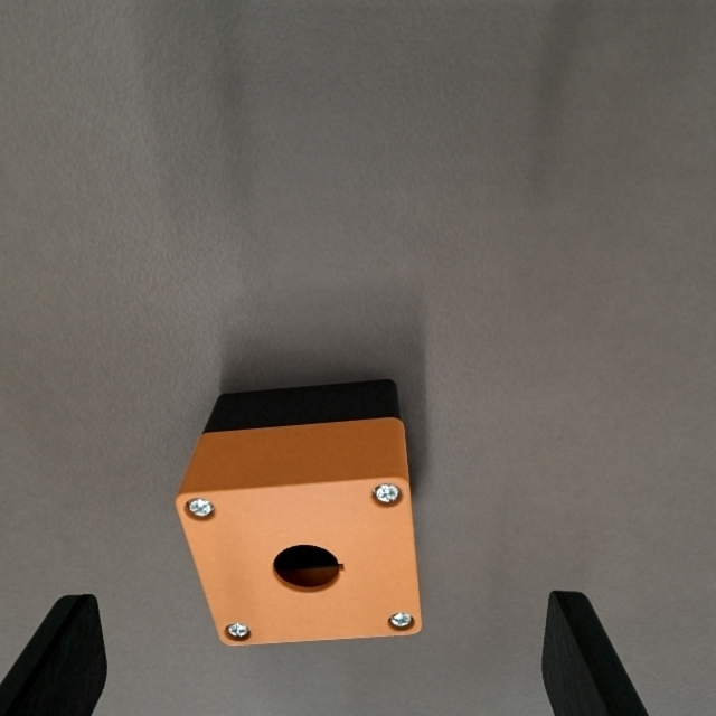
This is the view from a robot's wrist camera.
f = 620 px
Operator: left/right distance from the fingertips to point (x=207, y=65)
(in mm) Reply in plain English.
Robot: 39 mm left, more or less.
Operator: What's the approach-axis offset to point (x=97, y=69) from the fingertips? (in mm) Reply in plain English.
Robot: Roughly 96 mm ahead of the tips.
Operator: Next target point (x=665, y=170): what gripper-frame move gets the fingertips there? (in mm) Reply in plain English.
Robot: Travel 107 mm right, 83 mm up and 100 mm forward.
Operator: In image terms, is point (x=97, y=69) left of the end effector?
Robot: yes
